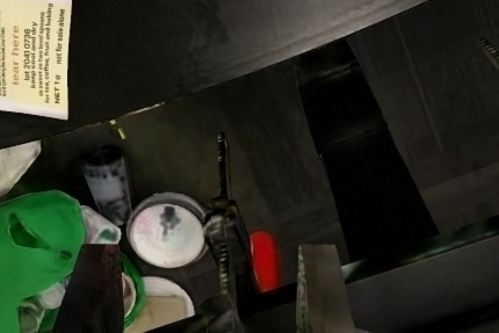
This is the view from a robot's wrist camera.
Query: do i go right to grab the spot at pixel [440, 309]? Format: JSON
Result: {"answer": true}
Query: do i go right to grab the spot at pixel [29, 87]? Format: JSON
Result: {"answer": false}
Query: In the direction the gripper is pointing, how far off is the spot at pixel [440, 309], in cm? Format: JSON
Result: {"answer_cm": 18.2}
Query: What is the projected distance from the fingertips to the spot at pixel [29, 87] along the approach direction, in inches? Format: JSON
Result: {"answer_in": 6.0}
